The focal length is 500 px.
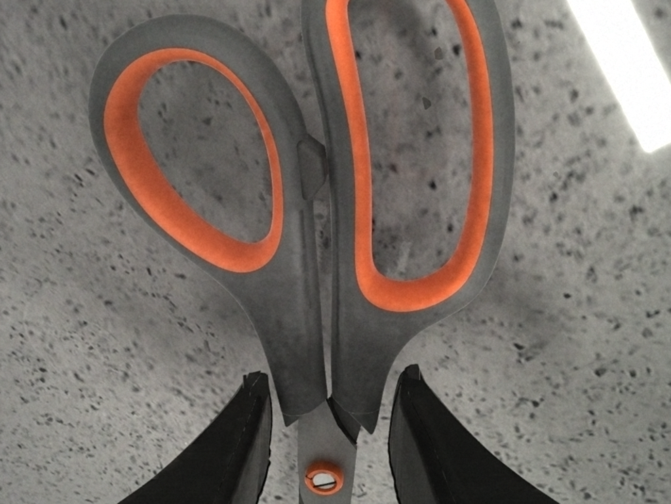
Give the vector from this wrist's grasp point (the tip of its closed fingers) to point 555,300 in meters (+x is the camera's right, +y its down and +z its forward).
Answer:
(0.066, -0.022, 0.023)

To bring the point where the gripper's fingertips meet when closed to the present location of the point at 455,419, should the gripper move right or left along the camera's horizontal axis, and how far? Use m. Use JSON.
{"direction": "right", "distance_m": 0.025}

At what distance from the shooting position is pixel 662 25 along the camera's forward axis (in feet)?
0.381

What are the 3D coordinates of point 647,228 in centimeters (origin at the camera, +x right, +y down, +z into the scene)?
(8.4, -0.6, 13.6)

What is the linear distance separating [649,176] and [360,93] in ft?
0.287

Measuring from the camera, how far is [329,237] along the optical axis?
0.501ft

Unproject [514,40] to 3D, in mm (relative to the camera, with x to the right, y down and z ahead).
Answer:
(43, -51, 122)

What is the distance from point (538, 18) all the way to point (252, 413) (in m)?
0.111

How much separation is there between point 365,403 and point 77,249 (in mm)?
114

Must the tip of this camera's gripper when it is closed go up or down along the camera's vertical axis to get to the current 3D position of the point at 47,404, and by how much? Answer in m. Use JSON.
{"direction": "down", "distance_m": 0.026}

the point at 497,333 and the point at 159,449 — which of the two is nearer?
the point at 497,333

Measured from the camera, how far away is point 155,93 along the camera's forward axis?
0.469 ft

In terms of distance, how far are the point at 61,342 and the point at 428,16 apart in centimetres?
16.9

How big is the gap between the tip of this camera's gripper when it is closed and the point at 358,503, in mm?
97

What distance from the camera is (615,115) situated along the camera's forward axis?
0.126m

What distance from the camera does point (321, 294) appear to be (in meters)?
0.162

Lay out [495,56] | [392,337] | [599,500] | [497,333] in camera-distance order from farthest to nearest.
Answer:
[599,500]
[497,333]
[392,337]
[495,56]

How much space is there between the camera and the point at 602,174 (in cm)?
13.2

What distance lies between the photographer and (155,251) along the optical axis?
6.51 inches

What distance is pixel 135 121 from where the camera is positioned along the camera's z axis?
3.85 inches

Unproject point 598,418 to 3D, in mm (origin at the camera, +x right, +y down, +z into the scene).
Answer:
(85, 54, 163)

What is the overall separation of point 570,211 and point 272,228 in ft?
0.282

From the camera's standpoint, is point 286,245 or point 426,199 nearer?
point 286,245

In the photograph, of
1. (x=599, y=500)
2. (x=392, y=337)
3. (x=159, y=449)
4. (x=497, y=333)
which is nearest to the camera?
(x=392, y=337)

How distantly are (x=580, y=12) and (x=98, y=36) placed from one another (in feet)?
0.408

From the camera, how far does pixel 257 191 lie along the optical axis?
150 millimetres

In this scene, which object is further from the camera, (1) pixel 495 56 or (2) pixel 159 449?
(2) pixel 159 449
